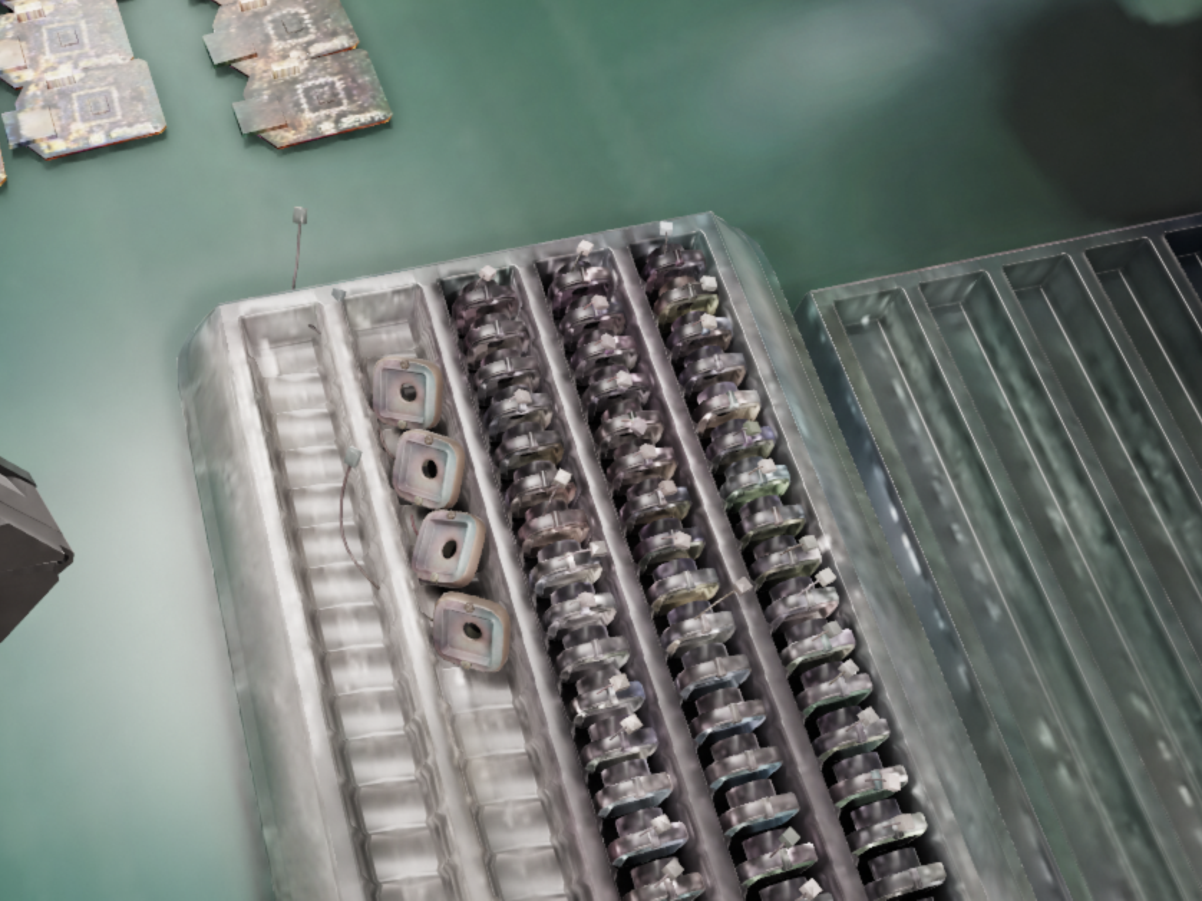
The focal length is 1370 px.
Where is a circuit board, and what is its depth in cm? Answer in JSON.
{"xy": [317, 105], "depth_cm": 56.4}
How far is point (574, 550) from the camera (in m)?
0.439
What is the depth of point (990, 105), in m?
0.592
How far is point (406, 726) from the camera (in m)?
0.426
